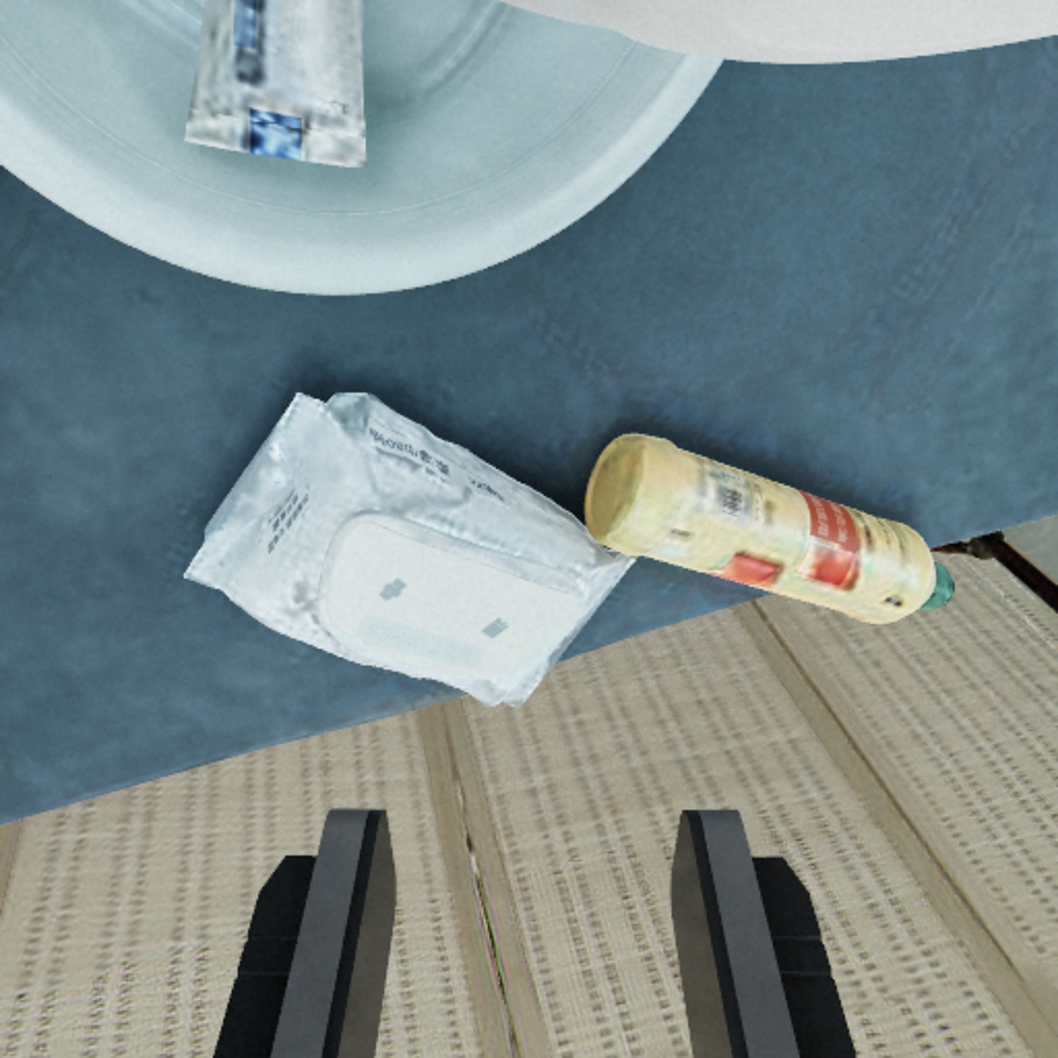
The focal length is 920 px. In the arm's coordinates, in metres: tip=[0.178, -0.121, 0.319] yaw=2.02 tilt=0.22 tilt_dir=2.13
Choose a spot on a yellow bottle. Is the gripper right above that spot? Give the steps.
Yellow bottle: at (744, 519)
Where the gripper would land: (377, 286)
Offset right in the picture ≈ 0.169 m
Offset up in the picture ≈ -0.145 m
Picture right, in the arm's axes = (cos(yaw), sin(yaw)) = (cos(2.02), sin(2.02)) = (-0.434, 0.901)
Picture up, in the arm's axes = (-sin(yaw), cos(yaw)) = (-0.901, -0.434)
Move = offset right × picture right + offset up × picture up = 0.169 × (-0.434, 0.901) + (-0.145) × (-0.901, -0.434) = (0.057, 0.215) m
Target = tip + move = (0.178, -0.121) + (0.057, 0.215) = (0.235, 0.094) m
Length of the move = √(0.057² + 0.215²) = 0.222 m
Lined up (within 0.02 m)? 0.222 ≥ 0.02, so no
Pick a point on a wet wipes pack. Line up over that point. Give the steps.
Wet wipes pack: at (391, 550)
Where the gripper would land: (377, 286)
Offset right in the picture ≈ -0.002 m
Offset up in the picture ≈ -0.124 m
Picture right, in the arm's axes = (cos(yaw), sin(yaw)) = (cos(2.02), sin(2.02)) = (-0.434, 0.901)
Picture up, in the arm's axes = (-sin(yaw), cos(yaw)) = (-0.901, -0.434)
Move = offset right × picture right + offset up × picture up = -0.002 × (-0.434, 0.901) + (-0.124) × (-0.901, -0.434) = (0.113, 0.052) m
Target = tip + move = (0.178, -0.121) + (0.113, 0.052) = (0.291, -0.069) m
Length of the move = √(0.113² + 0.052²) = 0.124 m
Lined up already (within 0.02 m)? 0.124 ≥ 0.02, so no
